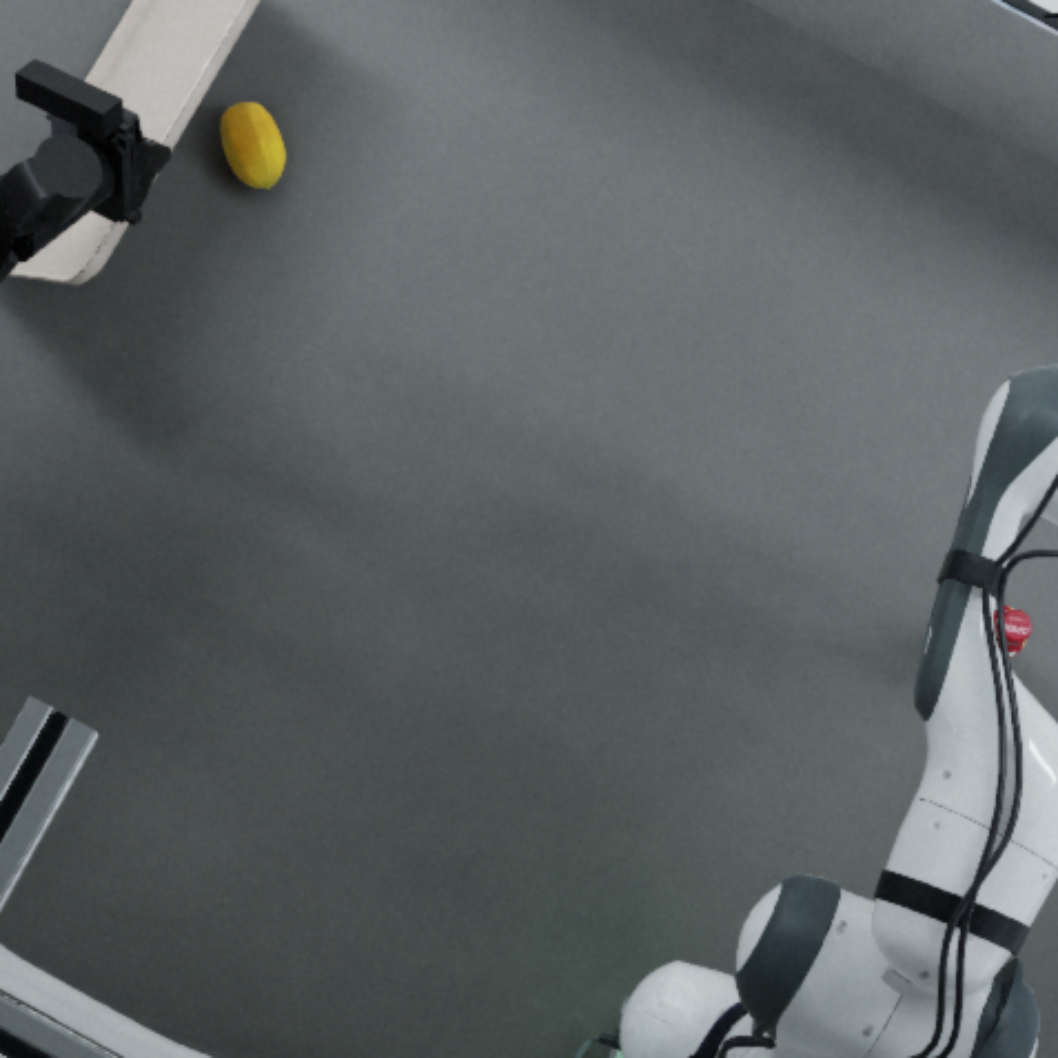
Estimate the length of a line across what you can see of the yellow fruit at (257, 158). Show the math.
Physical size ≈ 8.1 cm
Opposite edges: (239, 104), (267, 188)
Size in the image = √((267 - 239)² + (188 - 104)²) = 89 px
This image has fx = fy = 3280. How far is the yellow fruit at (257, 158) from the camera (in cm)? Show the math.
Depth = focal length × physical size / size in the image = 3280 × 8.1 / 89 = 298.5 cm
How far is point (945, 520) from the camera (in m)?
3.036
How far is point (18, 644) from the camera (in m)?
2.931
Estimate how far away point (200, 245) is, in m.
3.026
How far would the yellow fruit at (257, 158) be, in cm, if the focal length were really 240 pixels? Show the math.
Depth = focal length × physical size / size in the image = 240 × 8.1 / 89 = 21.8 cm
